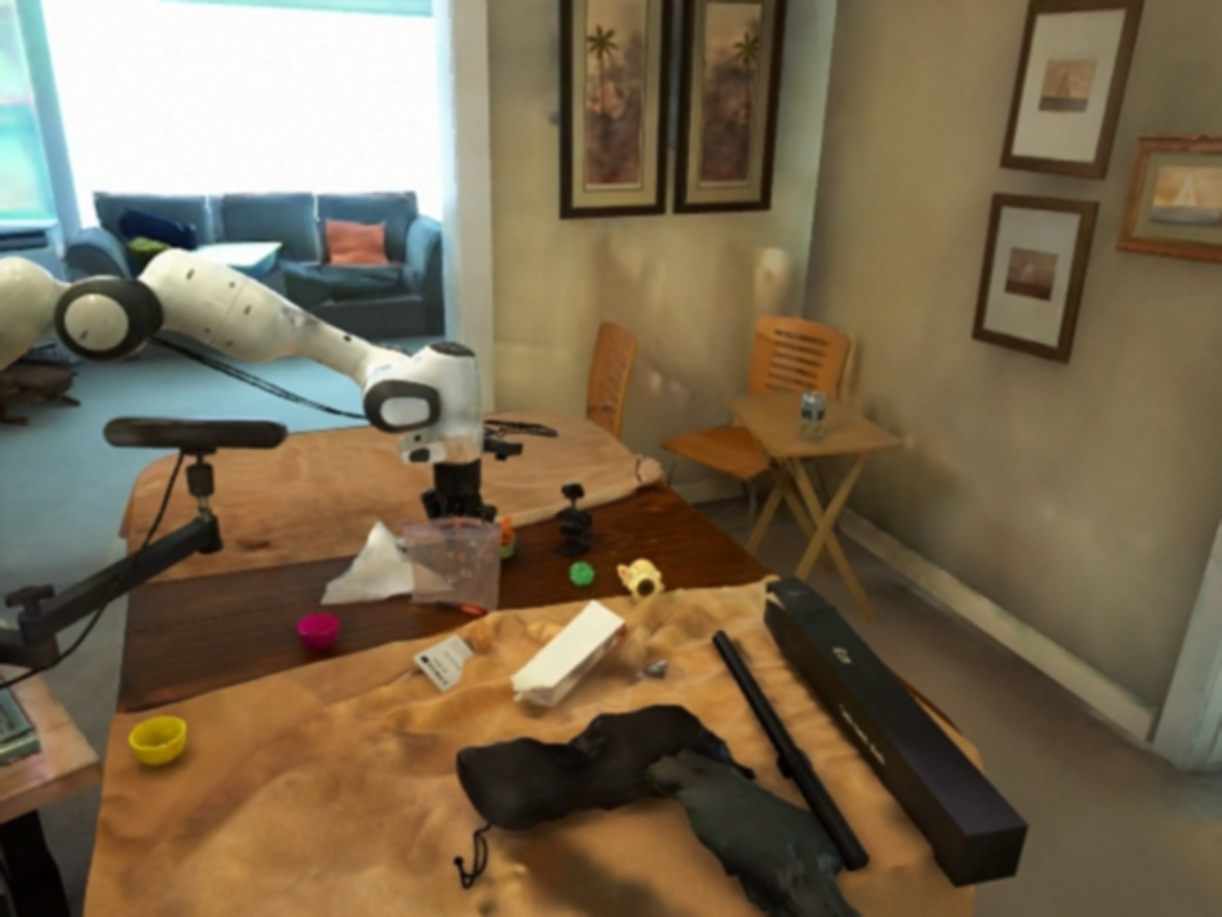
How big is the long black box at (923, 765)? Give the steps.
Actual span: about 49.9 cm
Endpoints: (783, 578), (1007, 878)
Span in the image = sqrt((1007 - 783)^2 + (878 - 578)^2) = 374 px
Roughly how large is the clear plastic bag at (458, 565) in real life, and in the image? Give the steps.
Actual span: about 13.2 cm
Endpoints: (412, 565), (499, 565)
Span in the image = 499 - 412 = 87 px
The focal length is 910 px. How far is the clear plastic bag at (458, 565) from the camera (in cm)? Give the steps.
Depth = focal length * actual span / span in the image = 910 * 13.2 / 87 = 138.1 cm
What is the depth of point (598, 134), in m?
2.966
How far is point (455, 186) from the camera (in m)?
2.855
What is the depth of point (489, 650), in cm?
129.9
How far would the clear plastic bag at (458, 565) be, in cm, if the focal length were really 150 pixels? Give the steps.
Depth = focal length * actual span / span in the image = 150 * 13.2 / 87 = 22.8 cm
